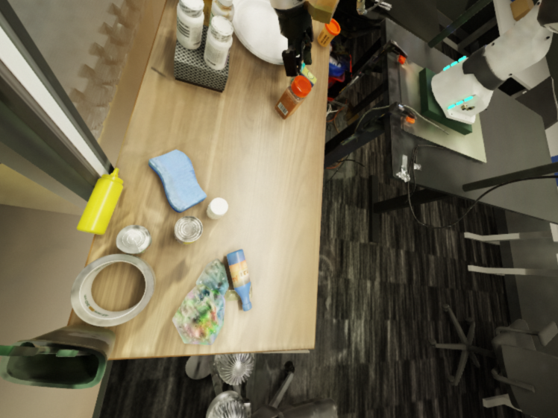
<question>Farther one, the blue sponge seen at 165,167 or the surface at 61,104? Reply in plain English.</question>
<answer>Between the blue sponge seen at 165,167 and the surface at 61,104, the one lying at greater depth is the blue sponge seen at 165,167.</answer>
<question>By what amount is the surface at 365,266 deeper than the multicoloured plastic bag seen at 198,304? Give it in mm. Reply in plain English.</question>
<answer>The distance from the camera to the surface at 365,266 exceeds that to the multicoloured plastic bag seen at 198,304 by 1552 mm.</answer>
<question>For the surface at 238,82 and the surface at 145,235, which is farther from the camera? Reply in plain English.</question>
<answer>Ranking the surface at 238,82 and the surface at 145,235 by depth, the farther comes out as the surface at 238,82.</answer>
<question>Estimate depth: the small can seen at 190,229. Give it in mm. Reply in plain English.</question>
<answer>The depth of the small can seen at 190,229 is 405 mm.</answer>
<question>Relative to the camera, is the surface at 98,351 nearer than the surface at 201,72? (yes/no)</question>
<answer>yes</answer>
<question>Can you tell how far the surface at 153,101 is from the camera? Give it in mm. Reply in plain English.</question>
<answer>The z-distance from the camera to the surface at 153,101 is 482 mm.</answer>
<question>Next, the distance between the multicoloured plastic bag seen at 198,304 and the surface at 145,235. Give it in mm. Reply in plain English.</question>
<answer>A straight line from the multicoloured plastic bag seen at 198,304 to the surface at 145,235 would be 154 mm long.</answer>
